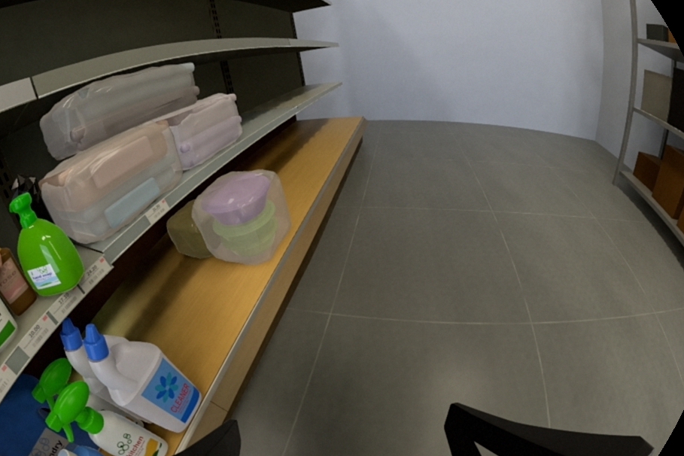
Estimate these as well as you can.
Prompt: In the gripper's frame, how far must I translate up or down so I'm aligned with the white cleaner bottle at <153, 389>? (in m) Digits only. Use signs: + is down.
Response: 0.180

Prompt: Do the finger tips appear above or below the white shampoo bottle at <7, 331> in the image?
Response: Below.

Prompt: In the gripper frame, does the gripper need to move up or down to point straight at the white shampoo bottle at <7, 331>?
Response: down

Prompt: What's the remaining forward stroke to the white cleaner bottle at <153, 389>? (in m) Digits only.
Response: 0.225

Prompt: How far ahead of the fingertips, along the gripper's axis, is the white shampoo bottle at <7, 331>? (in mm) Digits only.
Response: 94

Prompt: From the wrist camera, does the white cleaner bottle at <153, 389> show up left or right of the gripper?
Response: left

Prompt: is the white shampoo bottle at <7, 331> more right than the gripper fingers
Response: No.

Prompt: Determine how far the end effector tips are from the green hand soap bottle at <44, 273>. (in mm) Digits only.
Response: 394

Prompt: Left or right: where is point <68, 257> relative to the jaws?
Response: left

